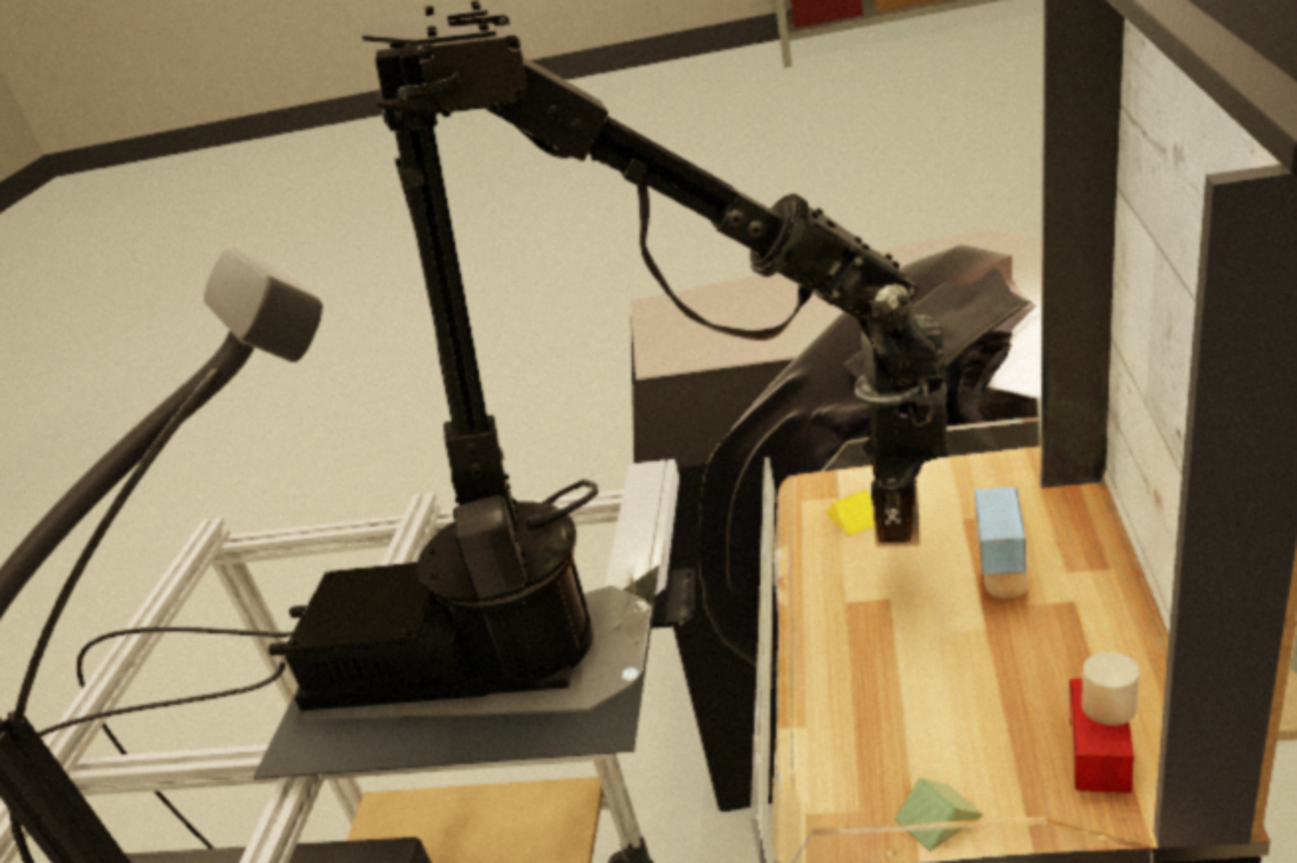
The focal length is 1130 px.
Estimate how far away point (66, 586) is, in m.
0.473
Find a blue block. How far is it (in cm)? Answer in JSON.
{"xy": [997, 531], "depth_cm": 73.1}
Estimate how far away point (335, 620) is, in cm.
75.6
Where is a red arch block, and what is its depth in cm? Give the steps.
Position in the image: (1103, 757)
Opposite edges: (1073, 738), (1130, 734)
Span in pixels = sqrt((1130 - 1073)**2 + (738 - 734)**2) = 57 px
True span ~ 2.9 cm
Depth = focal length * true span / span in pixels = 1130 * 2.9 / 57 = 57.5 cm
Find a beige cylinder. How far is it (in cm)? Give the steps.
Position in the image: (1103, 681)
Opposite edges: (1109, 724), (1112, 651)
Span in pixels = sqrt((1112 - 1109)**2 + (724 - 651)**2) = 73 px
True span ~ 4.0 cm
Depth = focal length * true span / span in pixels = 1130 * 4.0 / 73 = 61.9 cm
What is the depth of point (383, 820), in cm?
122.3
